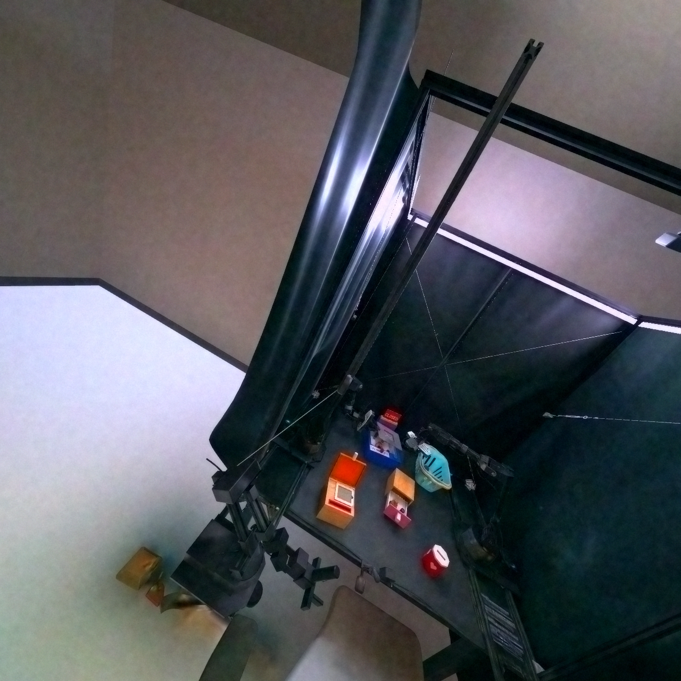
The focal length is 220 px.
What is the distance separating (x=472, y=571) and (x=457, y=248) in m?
1.50

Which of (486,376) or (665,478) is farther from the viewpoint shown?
(486,376)

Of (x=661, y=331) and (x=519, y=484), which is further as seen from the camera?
(x=519, y=484)

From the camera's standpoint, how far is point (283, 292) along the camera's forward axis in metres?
0.39

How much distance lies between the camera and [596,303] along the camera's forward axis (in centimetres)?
101.2

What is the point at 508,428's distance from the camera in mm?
1283

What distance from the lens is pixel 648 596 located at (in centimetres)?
62.6

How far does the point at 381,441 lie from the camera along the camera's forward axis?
55.25 inches

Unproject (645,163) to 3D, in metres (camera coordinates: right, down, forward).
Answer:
(0.519, -0.301, 0.366)

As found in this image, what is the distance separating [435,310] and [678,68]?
123.9 centimetres

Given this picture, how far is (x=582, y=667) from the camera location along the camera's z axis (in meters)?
0.66

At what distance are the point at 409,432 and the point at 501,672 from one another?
77.6cm

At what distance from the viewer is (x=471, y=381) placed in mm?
1268

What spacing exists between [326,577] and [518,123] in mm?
1069

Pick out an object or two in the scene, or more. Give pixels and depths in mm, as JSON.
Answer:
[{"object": "teal basket", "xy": [447, 480], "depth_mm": 1218}, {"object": "charity tin", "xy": [435, 558], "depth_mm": 851}, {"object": "cabinet", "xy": [399, 481], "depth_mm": 1088}]

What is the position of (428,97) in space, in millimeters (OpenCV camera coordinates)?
(176, -486, 429)

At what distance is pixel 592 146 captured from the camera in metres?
0.38

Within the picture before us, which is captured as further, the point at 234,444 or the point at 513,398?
the point at 513,398
